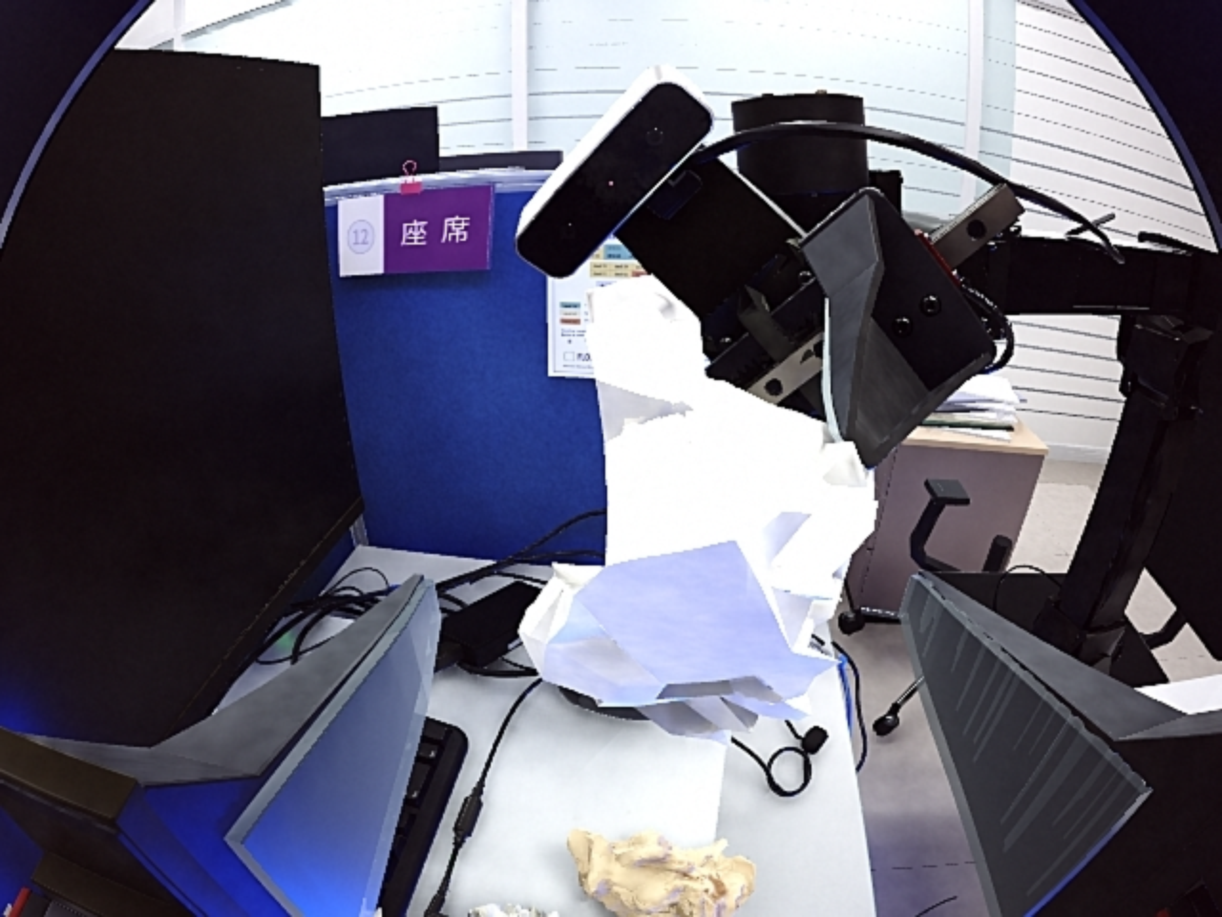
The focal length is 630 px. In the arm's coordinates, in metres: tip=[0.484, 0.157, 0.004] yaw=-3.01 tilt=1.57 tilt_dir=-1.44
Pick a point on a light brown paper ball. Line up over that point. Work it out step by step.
Light brown paper ball: pixel (629, 887)
Spot straight below the gripper: (670, 694)
Error right in the picture: about -0.001 m
Error up in the picture: about 0.075 m, after correcting for the viewing angle (in raw pixels, the point is below the landing spot)
Picture right, in the arm's axes = (cos(yaw), sin(yaw)) = (cos(-3.01), sin(-3.01)) = (-0.991, -0.131)
Picture up, in the arm's axes = (-sin(yaw), cos(yaw)) = (0.131, -0.991)
Move = error right * picture right + error up * picture up = -0.001 * (-0.991, -0.131) + 0.075 * (0.131, -0.991) = (0.011, -0.074) m
Goal = tip + move = (0.484, 0.157) + (0.011, -0.074) = (0.495, 0.083) m
Length of the move = sqrt(0.011^2 + (-0.074)^2) = 0.075 m
Lined up to begin with (within 0.02 m)? 0.075 >= 0.02, so no
